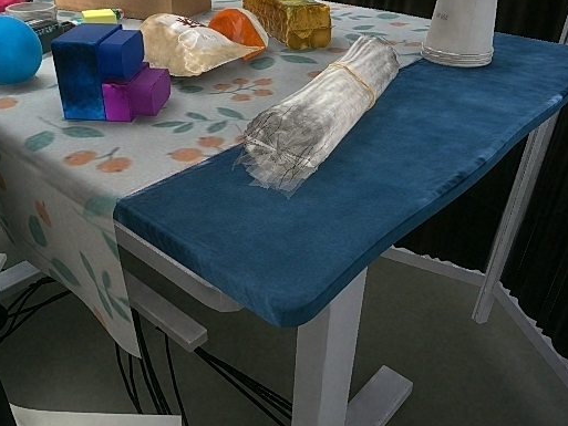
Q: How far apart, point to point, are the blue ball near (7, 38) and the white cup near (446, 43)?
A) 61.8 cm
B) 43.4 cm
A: B)
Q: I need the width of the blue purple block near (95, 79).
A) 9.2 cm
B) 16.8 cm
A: A)
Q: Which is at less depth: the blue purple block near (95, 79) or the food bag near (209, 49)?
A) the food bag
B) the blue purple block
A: B)
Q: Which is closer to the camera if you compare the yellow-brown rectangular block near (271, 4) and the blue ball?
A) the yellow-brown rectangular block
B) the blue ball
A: B)
